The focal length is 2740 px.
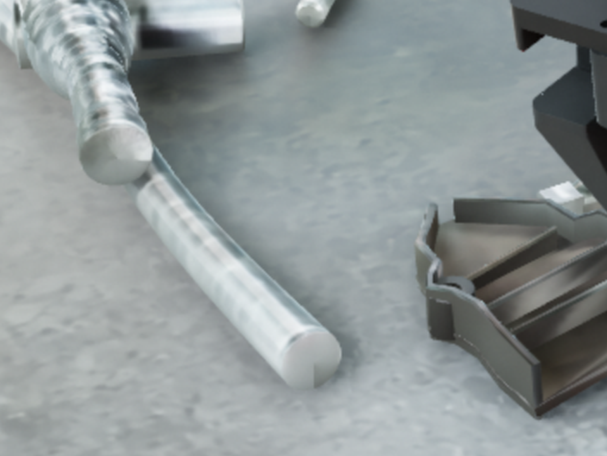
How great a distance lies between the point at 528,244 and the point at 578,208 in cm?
4.3

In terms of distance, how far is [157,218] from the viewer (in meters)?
0.998

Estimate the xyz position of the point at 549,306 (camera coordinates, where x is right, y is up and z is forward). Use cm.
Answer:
(8.3, -2.6, 92.5)

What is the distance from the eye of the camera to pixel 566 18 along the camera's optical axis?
685 millimetres

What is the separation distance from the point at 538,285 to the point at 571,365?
3.3 cm

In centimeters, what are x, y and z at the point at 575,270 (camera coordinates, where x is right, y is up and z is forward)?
(9.2, -1.4, 92.3)

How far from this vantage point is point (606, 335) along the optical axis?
907 mm

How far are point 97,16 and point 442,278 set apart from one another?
210 mm

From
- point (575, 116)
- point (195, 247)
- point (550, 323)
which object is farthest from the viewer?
point (195, 247)

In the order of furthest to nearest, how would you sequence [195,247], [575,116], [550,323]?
[195,247] > [550,323] > [575,116]

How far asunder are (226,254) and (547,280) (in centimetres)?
11.7

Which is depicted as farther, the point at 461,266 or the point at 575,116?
the point at 461,266

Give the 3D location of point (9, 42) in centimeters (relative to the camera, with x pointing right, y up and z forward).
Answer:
(-12.0, 7.6, 113.3)

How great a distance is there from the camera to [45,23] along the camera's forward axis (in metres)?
1.080

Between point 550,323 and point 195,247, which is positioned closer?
point 550,323

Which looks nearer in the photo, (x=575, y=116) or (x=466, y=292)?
(x=575, y=116)

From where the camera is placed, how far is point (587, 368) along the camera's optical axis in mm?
895

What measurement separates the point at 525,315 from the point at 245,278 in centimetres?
9.8

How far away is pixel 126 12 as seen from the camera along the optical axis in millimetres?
1097

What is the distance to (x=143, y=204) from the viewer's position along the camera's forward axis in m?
1.009

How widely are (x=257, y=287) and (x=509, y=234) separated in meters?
0.095

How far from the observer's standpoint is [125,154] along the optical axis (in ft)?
3.285

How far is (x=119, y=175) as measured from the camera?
3.302 feet
